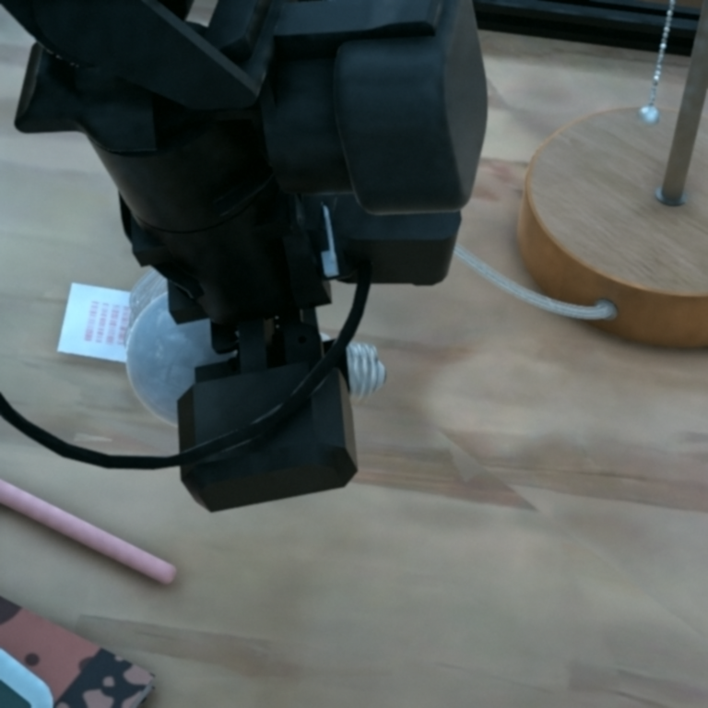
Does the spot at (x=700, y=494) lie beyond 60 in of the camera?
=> no
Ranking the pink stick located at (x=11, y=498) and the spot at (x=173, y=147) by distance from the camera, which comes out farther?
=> the pink stick located at (x=11, y=498)
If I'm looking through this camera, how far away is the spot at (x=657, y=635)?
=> 33.9 in
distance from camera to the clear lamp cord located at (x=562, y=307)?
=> 37.6 in
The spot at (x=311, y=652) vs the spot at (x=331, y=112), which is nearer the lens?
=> the spot at (x=331, y=112)
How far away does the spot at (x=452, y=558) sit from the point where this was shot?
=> 34.8 in
